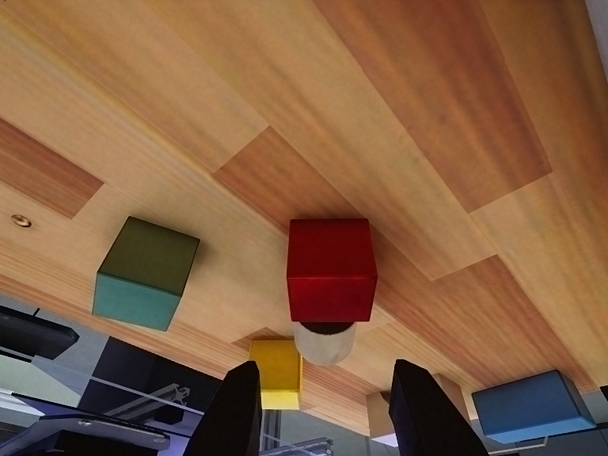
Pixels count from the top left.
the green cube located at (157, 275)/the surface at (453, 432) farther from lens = green cube located at (157, 275)
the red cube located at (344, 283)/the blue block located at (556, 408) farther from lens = blue block
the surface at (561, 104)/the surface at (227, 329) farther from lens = surface at (227, 329)
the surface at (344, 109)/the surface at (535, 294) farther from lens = surface at (535, 294)
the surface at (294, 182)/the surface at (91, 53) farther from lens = surface at (294, 182)
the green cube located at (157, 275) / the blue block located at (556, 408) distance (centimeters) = 24.7
